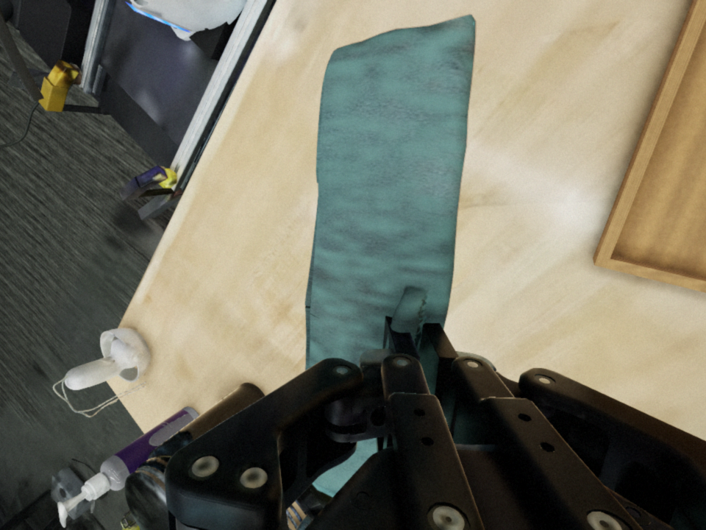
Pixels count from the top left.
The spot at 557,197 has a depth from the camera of 35.3 cm.
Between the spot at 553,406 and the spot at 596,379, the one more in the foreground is the spot at 553,406.
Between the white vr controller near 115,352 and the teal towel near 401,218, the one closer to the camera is the teal towel.
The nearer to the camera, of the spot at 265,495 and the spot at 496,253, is the spot at 265,495.
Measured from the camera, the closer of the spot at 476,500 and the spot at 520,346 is the spot at 476,500.
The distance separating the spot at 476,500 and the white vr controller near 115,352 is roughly 70.0 cm.
